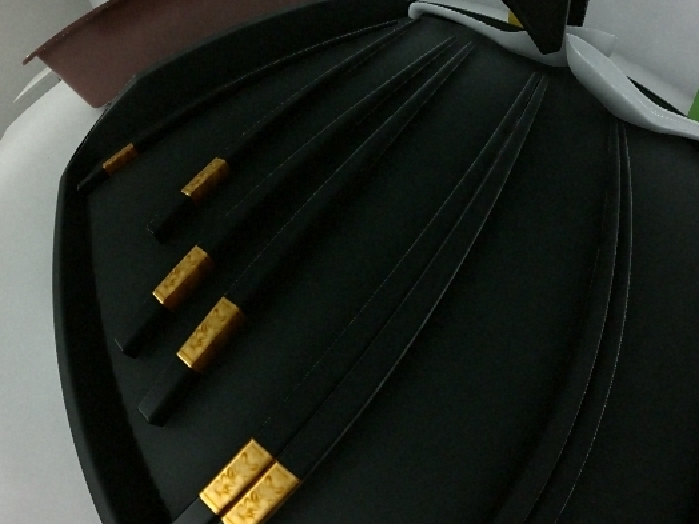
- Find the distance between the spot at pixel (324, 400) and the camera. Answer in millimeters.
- roughly 62mm
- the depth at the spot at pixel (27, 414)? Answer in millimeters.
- roughly 68mm
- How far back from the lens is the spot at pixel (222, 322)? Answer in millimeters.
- roughly 72mm
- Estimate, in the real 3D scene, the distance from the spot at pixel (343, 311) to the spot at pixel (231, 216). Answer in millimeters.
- roughly 44mm
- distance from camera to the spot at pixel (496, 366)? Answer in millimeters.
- roughly 67mm
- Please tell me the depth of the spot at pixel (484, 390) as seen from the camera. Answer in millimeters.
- roughly 64mm
